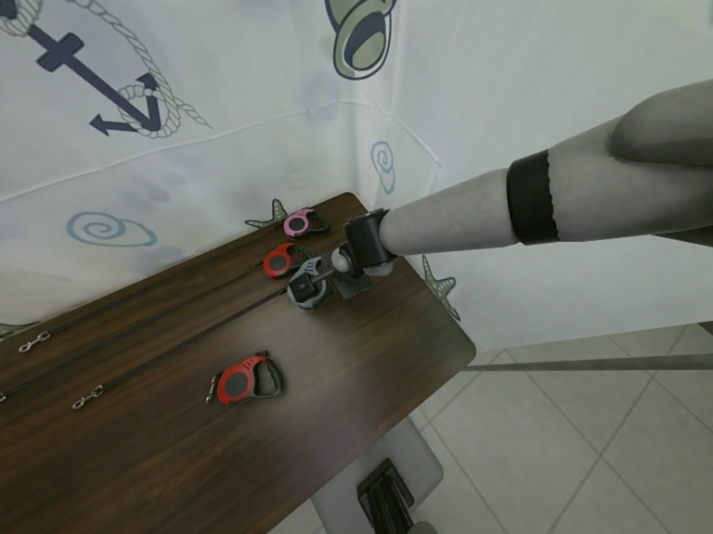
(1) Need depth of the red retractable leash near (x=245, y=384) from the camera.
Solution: 452 mm
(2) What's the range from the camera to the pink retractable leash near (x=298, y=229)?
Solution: 619 mm
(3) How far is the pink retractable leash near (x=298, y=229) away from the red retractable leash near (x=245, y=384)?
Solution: 387 mm
